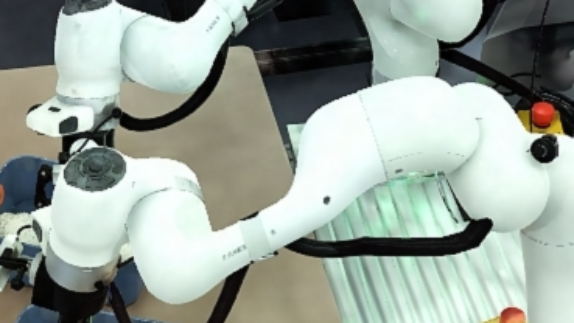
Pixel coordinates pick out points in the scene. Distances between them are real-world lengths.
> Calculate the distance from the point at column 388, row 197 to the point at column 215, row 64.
2.3 ft.
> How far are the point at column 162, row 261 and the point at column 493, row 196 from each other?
1.3 ft.
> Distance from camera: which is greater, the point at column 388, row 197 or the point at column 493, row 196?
The point at column 388, row 197.
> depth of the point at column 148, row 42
7.9 ft.
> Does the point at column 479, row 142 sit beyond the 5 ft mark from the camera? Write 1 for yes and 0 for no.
1
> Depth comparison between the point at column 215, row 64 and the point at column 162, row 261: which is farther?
The point at column 215, row 64.
